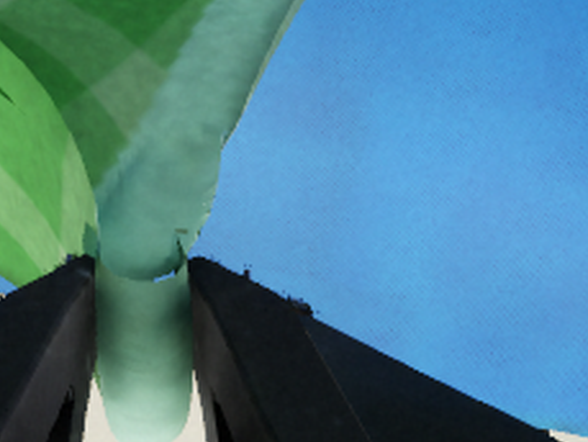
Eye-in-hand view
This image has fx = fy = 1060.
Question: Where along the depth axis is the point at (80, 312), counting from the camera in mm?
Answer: 135

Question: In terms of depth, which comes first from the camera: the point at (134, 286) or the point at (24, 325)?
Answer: point at (24, 325)

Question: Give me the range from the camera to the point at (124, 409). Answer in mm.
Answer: 143

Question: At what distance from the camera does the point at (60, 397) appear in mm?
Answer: 122

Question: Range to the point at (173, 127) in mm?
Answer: 177

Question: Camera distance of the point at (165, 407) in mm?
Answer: 143

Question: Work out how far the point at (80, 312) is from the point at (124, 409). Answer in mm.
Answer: 17

